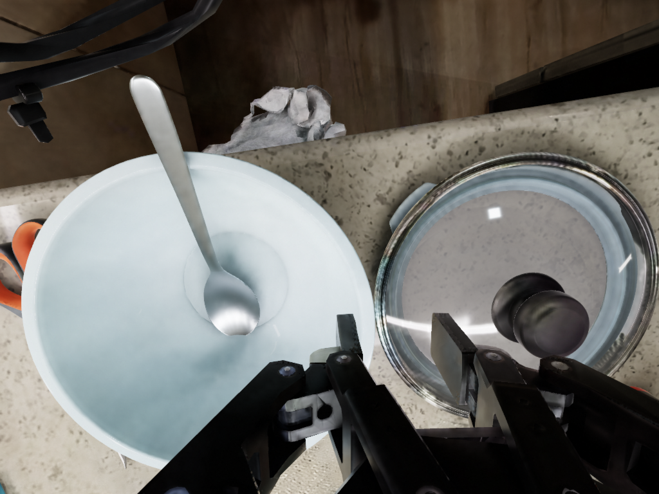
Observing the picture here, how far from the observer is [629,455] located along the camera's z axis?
0.097 meters

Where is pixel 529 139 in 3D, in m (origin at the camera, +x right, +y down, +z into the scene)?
(0.136, -0.073, 0.252)

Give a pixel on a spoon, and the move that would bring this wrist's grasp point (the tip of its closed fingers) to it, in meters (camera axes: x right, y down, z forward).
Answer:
[226,307], offset (-0.104, 0.005, 0.105)

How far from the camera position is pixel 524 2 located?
99.6 centimetres

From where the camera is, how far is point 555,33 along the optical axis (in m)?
1.014

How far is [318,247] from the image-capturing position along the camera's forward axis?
0.760 ft

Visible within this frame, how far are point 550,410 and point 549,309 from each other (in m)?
0.137

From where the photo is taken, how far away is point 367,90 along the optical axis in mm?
1046

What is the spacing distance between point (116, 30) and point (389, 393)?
80.0 centimetres

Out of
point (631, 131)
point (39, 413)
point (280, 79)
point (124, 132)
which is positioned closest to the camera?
point (631, 131)

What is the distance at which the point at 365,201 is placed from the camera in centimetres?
26.1

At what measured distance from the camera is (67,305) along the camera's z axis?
0.690 ft

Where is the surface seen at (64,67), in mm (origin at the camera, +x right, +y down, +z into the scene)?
(-79, -54, 110)

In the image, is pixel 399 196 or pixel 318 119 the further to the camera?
pixel 318 119

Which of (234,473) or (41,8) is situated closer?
(234,473)

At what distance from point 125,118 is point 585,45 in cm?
117.8

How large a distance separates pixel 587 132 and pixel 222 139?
3.236ft

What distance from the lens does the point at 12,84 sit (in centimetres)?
10.4
